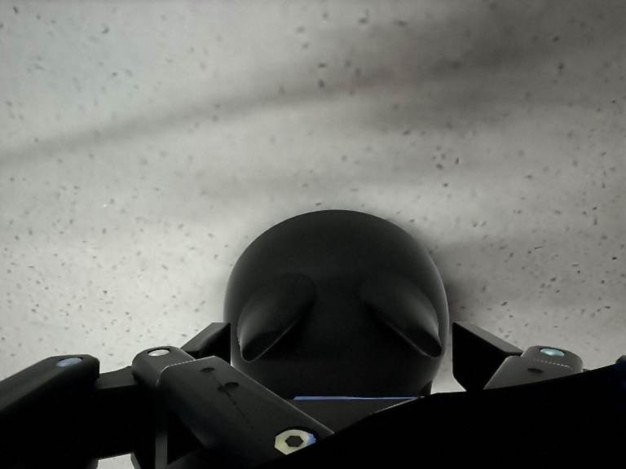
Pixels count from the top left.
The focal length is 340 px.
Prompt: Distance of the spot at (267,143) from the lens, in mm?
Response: 159 millimeters.

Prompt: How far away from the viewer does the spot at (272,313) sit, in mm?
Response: 126 millimeters.

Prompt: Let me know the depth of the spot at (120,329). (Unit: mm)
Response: 197 millimeters.

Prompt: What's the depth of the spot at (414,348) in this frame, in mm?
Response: 137 millimeters.

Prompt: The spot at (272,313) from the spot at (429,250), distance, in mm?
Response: 95 millimeters.

